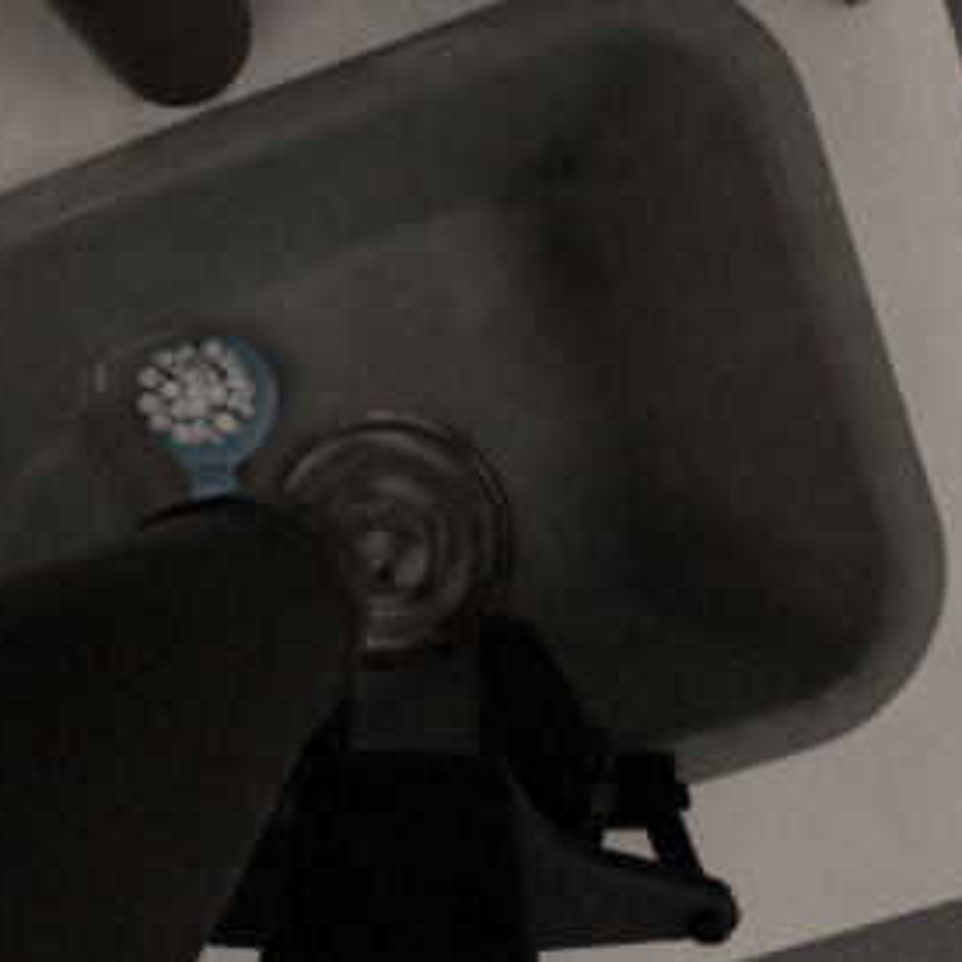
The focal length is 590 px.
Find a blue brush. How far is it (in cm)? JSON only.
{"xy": [194, 379], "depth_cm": 18.0}
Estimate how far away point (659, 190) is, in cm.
16.1
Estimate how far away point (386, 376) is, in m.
0.201
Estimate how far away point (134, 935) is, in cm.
2.0
